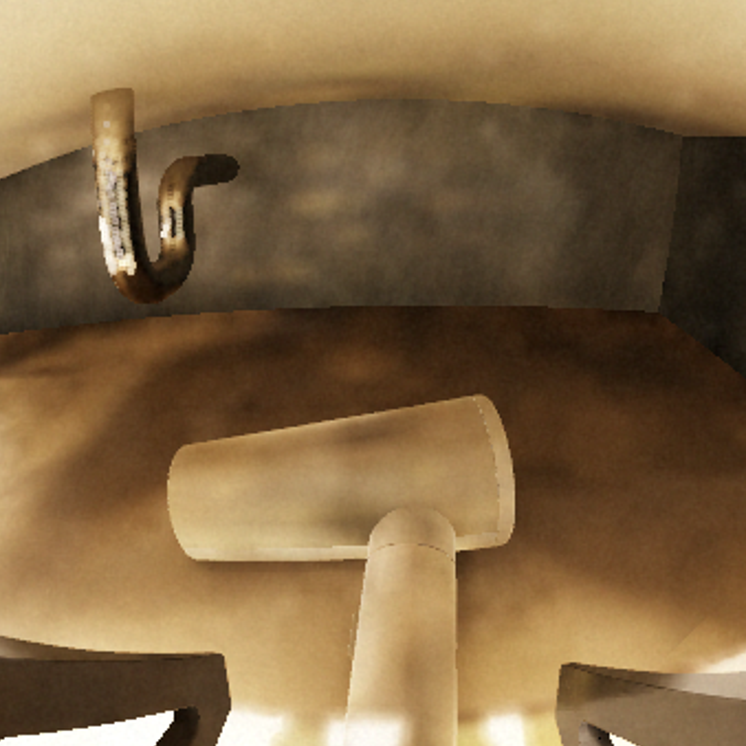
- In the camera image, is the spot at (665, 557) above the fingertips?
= yes
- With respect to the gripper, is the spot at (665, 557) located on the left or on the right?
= right
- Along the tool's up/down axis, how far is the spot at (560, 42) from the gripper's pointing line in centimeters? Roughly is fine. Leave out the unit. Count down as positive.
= -27
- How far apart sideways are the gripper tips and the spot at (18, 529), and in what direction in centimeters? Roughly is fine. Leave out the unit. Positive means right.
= -25
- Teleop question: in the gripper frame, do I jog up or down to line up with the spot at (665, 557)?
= down
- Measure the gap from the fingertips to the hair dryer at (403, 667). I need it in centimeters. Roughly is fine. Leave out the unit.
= 5
